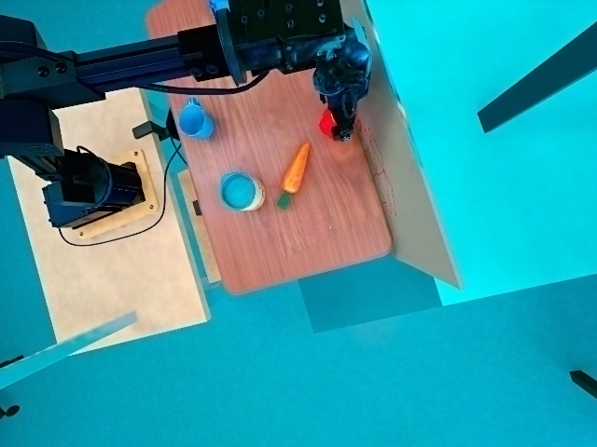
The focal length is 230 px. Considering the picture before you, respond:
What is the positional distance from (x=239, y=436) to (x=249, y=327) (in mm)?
603

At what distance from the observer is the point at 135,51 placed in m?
0.178

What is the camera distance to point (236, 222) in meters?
0.449

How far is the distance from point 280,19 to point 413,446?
5.144 feet

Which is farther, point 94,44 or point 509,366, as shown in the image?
point 94,44

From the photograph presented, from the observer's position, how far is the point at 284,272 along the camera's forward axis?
0.432 meters

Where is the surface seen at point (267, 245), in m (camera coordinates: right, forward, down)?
(-0.059, 0.437, 0.042)

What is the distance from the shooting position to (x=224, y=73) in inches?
7.64

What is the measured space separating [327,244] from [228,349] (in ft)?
3.703

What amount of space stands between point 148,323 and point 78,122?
1.599 ft

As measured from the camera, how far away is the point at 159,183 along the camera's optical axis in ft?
1.614

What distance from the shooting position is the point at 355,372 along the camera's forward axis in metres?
1.102

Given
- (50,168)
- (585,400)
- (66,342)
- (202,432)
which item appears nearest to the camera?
(50,168)

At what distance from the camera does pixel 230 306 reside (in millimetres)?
1227

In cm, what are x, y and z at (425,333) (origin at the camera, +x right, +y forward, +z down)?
(57.0, 103.3, 49.5)

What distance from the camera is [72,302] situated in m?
0.550

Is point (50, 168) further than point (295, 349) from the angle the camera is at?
No

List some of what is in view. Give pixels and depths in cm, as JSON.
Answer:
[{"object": "orange carrot", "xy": [300, 161], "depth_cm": 40.0}, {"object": "can", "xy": [258, 184], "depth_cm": 40.8}, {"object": "blue cup", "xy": [194, 122], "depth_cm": 45.1}]
